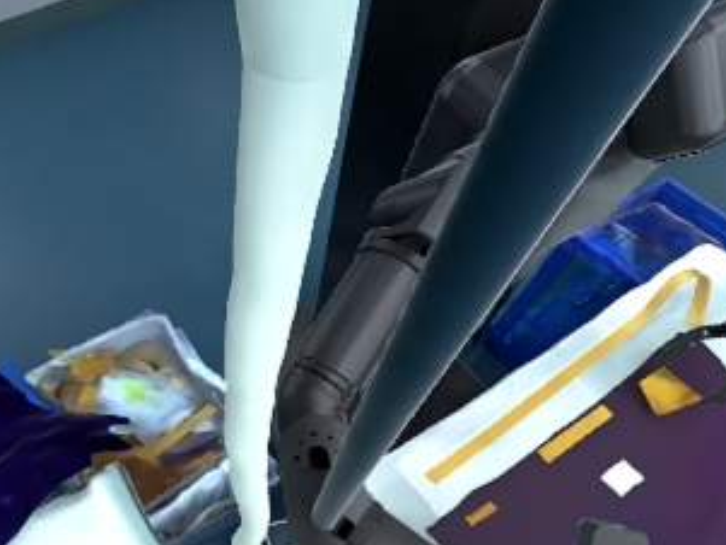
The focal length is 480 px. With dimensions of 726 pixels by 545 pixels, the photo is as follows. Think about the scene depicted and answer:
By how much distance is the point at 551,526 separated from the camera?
84.6cm

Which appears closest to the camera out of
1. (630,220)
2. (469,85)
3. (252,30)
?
(252,30)

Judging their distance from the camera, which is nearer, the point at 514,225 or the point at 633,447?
the point at 514,225

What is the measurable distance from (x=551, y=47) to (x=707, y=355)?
4.027 ft

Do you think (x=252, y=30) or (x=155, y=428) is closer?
(x=252, y=30)

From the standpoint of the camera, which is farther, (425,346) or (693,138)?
(693,138)

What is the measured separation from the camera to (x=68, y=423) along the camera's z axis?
79.7cm

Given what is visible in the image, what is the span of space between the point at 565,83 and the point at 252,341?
0.11 meters

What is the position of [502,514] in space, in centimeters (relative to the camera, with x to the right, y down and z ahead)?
(22.7, 41.8, 84.1)

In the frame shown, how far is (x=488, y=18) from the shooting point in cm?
71.1

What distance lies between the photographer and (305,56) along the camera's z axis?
9.9 cm

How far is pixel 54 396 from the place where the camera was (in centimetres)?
99.8

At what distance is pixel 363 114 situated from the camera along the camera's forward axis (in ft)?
2.92

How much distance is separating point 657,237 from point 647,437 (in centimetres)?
84.1

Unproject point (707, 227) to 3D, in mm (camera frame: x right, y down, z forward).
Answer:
(920, -75, 1779)

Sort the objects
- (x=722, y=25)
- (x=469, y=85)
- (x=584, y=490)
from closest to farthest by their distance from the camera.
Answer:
1. (x=722, y=25)
2. (x=469, y=85)
3. (x=584, y=490)

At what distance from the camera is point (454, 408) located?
1.44m

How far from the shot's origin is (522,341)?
1871 millimetres

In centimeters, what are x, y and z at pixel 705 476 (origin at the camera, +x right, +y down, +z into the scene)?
(55.9, 37.0, 96.5)

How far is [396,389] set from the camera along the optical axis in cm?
17.7

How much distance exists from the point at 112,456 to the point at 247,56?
1050 millimetres

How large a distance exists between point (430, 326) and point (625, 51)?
74mm
